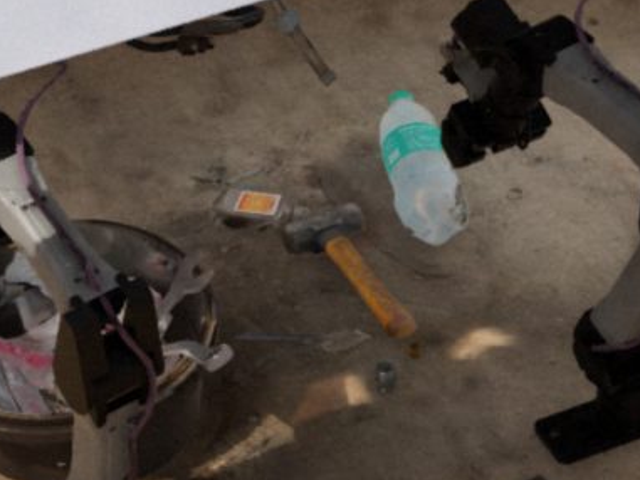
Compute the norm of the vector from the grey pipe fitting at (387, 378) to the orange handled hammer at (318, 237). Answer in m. 0.28
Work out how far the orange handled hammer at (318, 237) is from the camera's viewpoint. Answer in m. 3.23
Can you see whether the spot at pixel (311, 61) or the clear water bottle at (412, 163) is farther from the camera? clear water bottle at (412, 163)
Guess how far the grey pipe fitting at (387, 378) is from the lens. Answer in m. 3.02
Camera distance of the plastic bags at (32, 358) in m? 2.99
